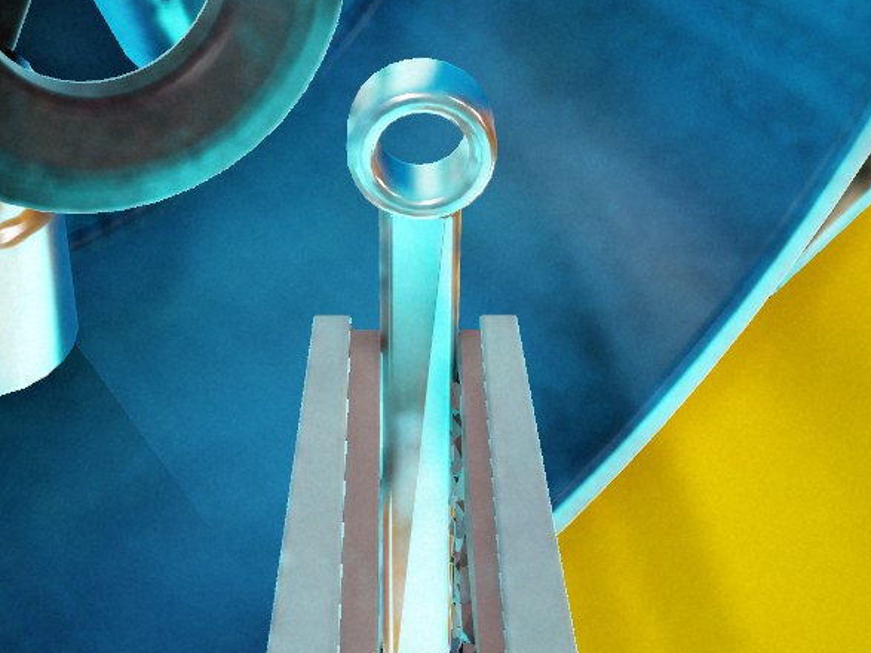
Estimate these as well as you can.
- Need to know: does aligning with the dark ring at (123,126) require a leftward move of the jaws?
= Yes
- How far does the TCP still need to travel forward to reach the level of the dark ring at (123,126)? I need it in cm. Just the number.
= 4.1
